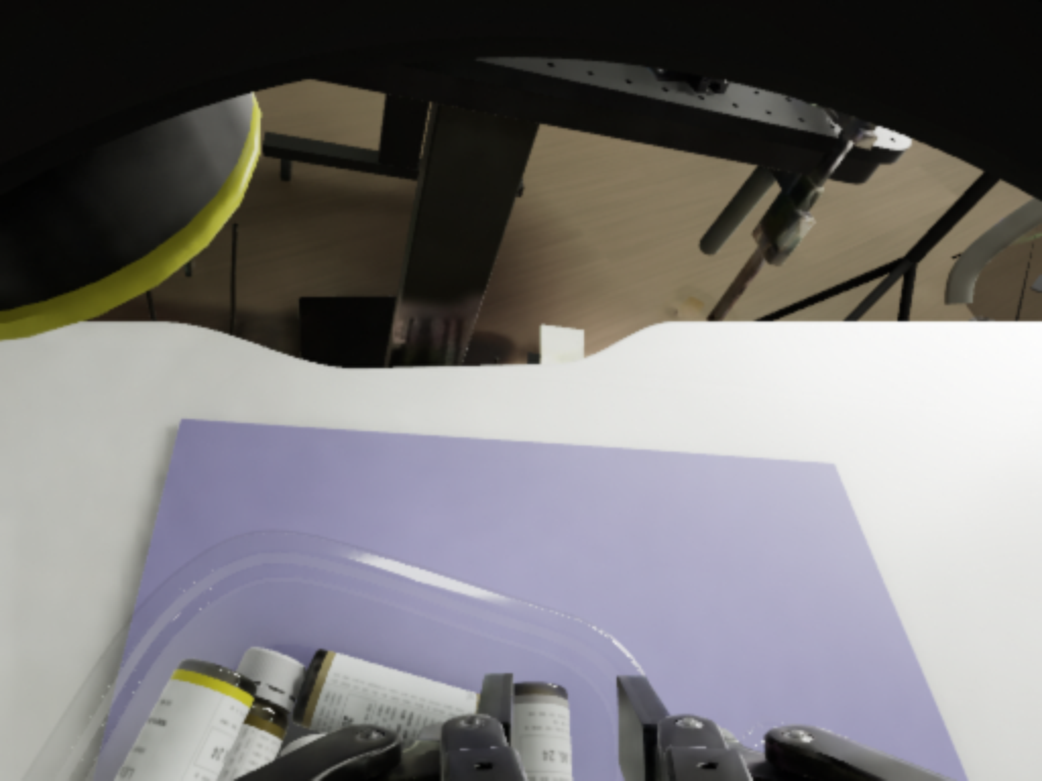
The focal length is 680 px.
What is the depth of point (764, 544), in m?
0.33
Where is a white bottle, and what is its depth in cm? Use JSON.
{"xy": [202, 747], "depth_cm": 17.8}
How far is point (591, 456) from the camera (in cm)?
32.9
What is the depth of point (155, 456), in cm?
27.3
